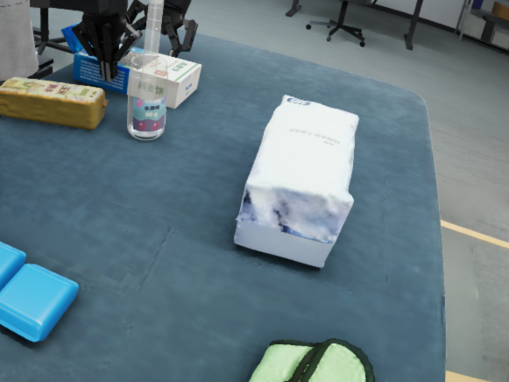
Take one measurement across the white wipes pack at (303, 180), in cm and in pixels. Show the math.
True size ≈ 9.9 cm
Endpoints: (252, 167), (349, 193)
Size in the image = sqrt((349 - 252)^2 + (193 - 167)^2) = 100 px
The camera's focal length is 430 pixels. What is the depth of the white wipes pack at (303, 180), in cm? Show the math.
Distance = focal length * true size / size in the image = 430 * 9.9 / 100 = 42.6 cm
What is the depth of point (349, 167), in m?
0.440
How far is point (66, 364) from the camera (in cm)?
29.4
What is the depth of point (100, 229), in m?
0.435
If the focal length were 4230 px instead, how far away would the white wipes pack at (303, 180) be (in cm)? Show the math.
Distance = focal length * true size / size in the image = 4230 * 9.9 / 100 = 418.8 cm
